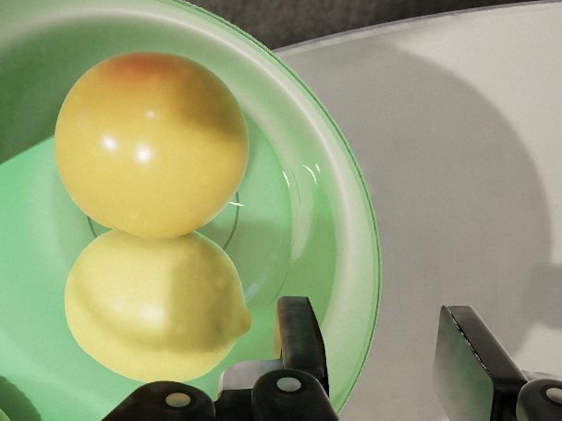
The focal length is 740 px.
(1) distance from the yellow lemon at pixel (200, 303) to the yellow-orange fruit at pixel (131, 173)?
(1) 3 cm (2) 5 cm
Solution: (2) 5 cm
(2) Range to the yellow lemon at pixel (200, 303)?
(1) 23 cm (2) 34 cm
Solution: (1) 23 cm
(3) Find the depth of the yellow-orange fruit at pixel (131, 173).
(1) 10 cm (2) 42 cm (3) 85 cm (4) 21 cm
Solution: (4) 21 cm
